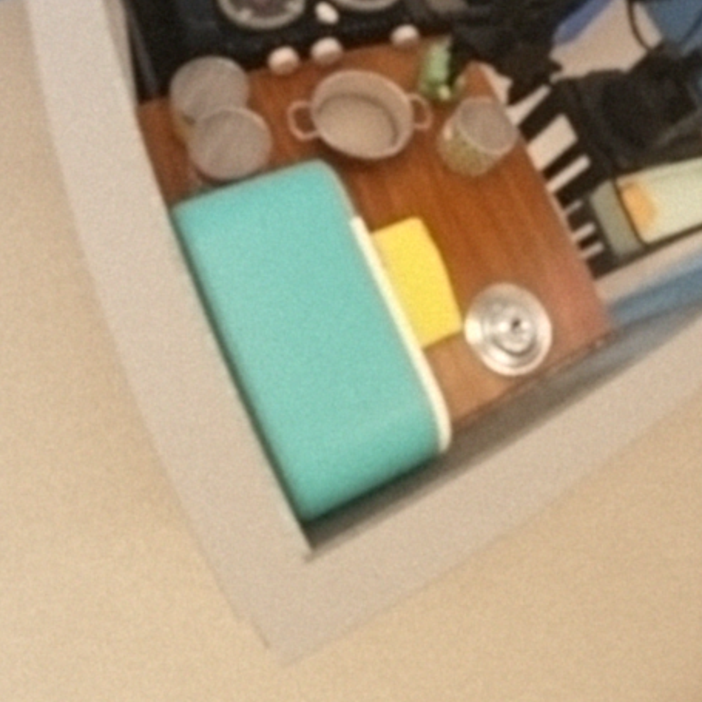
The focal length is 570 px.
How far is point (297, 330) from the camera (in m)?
0.33
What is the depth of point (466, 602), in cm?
121.4
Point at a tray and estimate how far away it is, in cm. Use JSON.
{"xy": [687, 181], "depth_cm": 77.6}
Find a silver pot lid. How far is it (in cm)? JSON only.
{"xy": [514, 324], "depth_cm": 53.3}
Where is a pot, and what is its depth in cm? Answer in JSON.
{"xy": [341, 114], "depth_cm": 52.6}
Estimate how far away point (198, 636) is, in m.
1.01
